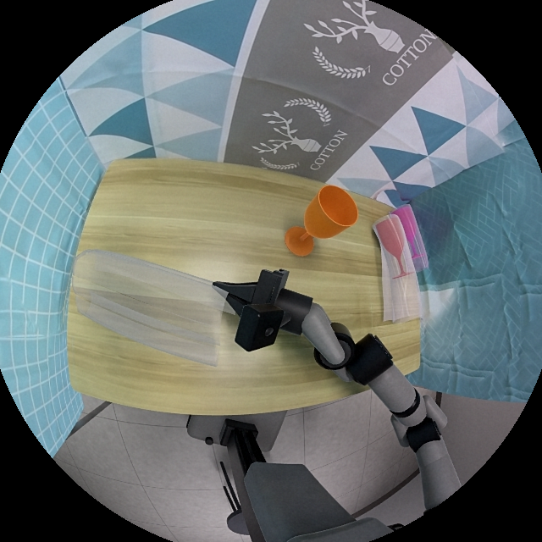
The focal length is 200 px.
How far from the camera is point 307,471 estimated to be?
330 millimetres

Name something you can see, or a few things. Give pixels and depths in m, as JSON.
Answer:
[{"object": "orange wine glass", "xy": [338, 205], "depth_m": 0.356}, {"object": "translucent whitish plastic wrap", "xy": [395, 269], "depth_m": 0.480}]

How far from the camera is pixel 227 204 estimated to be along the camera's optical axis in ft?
1.43

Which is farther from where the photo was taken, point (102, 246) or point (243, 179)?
point (243, 179)

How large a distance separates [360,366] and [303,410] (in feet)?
3.71

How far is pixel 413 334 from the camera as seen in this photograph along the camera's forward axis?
515mm

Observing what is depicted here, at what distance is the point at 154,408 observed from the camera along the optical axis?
28.2cm

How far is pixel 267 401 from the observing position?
35.2cm

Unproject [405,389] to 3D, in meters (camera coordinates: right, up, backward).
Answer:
(0.219, -0.193, -0.232)

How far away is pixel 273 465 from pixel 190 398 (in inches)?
12.07

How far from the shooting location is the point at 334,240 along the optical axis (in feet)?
1.63

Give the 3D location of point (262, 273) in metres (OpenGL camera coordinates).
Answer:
(-0.011, -0.004, -0.244)

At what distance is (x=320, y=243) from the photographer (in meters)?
0.48

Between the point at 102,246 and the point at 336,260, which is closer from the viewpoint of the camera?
the point at 102,246

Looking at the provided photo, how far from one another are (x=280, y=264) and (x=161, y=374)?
34.3 cm

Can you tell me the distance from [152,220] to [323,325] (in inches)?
15.67

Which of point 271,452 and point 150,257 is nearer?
point 150,257

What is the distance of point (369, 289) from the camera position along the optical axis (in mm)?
495
